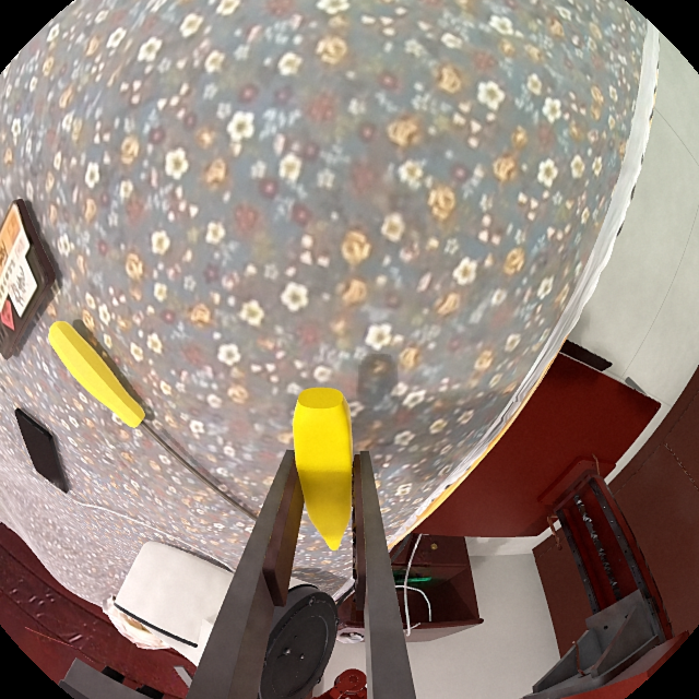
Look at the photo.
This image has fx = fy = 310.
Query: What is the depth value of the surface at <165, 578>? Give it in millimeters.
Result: 257mm
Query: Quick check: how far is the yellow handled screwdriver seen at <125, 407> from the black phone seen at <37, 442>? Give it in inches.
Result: 9.7in
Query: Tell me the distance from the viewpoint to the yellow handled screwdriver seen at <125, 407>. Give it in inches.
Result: 6.4in
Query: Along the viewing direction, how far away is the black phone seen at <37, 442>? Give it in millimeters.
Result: 219mm
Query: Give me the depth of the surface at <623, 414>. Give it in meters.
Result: 0.481m
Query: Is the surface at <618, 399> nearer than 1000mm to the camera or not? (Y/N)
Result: Y
